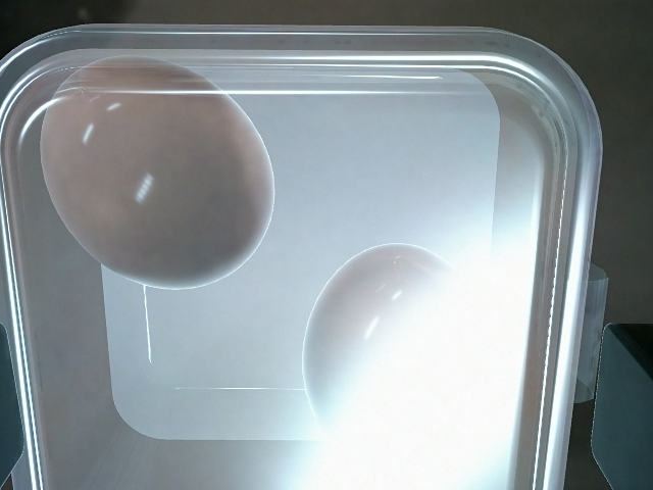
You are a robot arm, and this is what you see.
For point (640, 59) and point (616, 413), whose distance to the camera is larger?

That's point (640, 59).

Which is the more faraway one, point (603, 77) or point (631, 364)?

Point (603, 77) lies farther out.

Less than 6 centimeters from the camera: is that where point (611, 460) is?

no

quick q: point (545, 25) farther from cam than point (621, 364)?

yes

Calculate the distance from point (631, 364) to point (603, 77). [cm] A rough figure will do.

That's roughly 9 centimeters.

